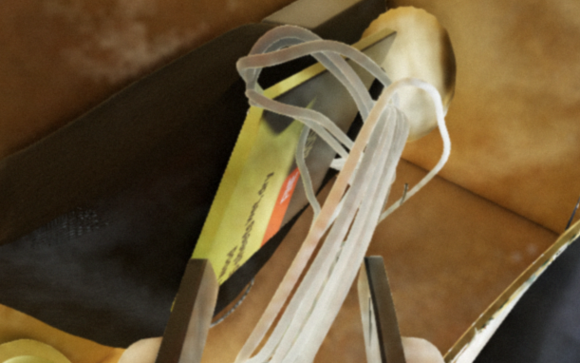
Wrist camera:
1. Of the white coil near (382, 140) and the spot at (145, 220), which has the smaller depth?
The white coil near (382, 140)
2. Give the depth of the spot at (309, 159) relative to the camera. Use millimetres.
Roughly 156 mm
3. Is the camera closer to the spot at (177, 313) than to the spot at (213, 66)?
Yes
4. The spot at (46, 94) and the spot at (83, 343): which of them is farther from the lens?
The spot at (83, 343)
